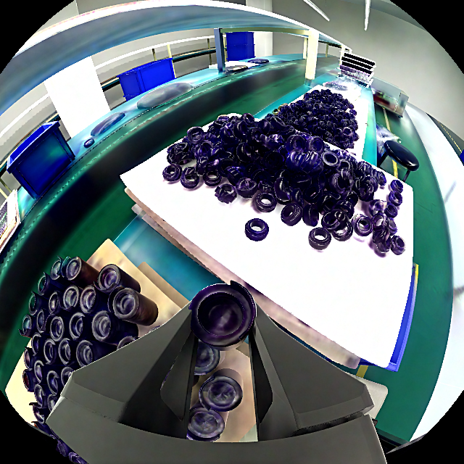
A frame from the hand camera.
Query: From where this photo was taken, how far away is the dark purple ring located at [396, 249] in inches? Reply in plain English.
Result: Somewhere near 6.7 inches.
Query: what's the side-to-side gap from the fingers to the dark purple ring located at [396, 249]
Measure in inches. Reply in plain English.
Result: It comes to 7.8 inches right.
